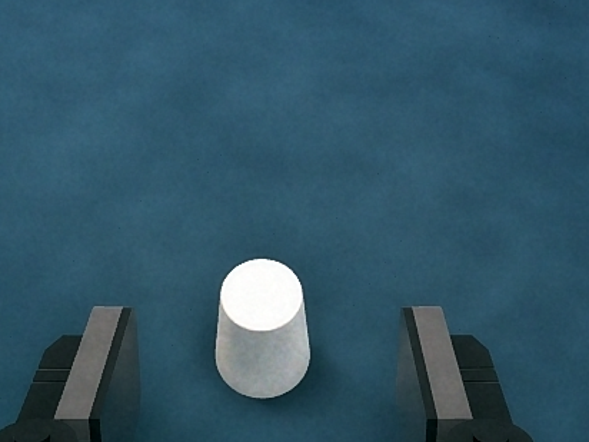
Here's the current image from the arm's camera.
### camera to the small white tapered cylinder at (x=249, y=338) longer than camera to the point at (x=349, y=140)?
No

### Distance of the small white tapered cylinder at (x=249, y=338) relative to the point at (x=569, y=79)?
11.3 centimetres

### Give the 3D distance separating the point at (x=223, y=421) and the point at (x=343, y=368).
2.7 centimetres

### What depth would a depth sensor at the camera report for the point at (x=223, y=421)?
Somewhere near 23.1 centimetres.

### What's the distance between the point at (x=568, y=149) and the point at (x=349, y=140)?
~5.0 centimetres

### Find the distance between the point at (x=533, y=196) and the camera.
Maybe 26.0 centimetres.

